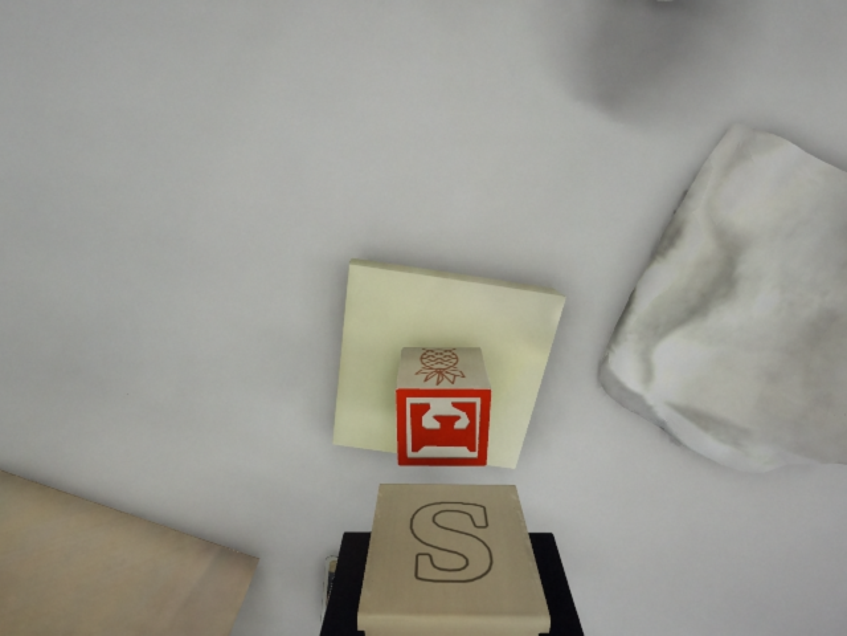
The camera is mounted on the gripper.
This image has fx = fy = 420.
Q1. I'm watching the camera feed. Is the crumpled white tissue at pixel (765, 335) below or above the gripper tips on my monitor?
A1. Above

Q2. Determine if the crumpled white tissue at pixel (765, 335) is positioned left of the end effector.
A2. No

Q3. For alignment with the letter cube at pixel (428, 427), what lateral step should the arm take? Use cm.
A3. left: 0.4

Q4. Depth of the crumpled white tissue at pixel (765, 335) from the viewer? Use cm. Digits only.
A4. 15.6

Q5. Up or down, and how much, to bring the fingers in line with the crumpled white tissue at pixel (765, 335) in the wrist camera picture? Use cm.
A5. up: 1.5

